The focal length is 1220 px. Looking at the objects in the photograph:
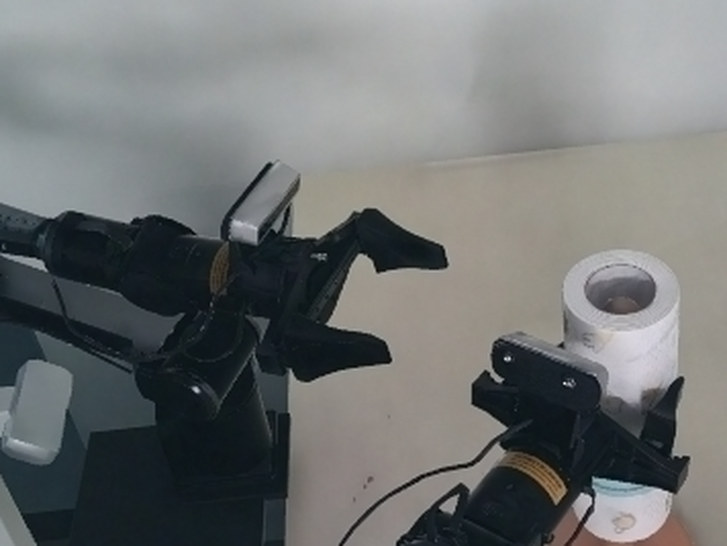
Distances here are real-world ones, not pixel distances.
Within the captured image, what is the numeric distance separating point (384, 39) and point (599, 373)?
72.1 centimetres

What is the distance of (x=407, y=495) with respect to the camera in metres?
1.150

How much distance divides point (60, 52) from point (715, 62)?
0.767 m

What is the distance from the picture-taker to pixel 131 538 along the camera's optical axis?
1122 mm

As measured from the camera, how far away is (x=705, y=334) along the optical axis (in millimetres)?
1248

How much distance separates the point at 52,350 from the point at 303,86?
1.881 feet

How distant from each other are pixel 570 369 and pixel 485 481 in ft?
0.304

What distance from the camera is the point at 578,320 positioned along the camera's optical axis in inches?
32.59

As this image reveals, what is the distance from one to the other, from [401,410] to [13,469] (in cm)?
123.3

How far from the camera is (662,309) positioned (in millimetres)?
821

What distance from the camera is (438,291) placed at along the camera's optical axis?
4.425 ft

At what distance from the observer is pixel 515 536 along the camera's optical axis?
0.754 meters

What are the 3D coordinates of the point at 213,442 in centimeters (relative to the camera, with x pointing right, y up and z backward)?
(-13.3, -15.1, -110.2)

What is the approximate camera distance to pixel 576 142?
4.932 ft

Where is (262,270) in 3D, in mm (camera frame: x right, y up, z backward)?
(-76, 2, -924)

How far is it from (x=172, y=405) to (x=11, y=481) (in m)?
1.275

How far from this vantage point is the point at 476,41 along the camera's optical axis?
55.22 inches

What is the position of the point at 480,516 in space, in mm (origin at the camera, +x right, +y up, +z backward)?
(74, -152, -761)
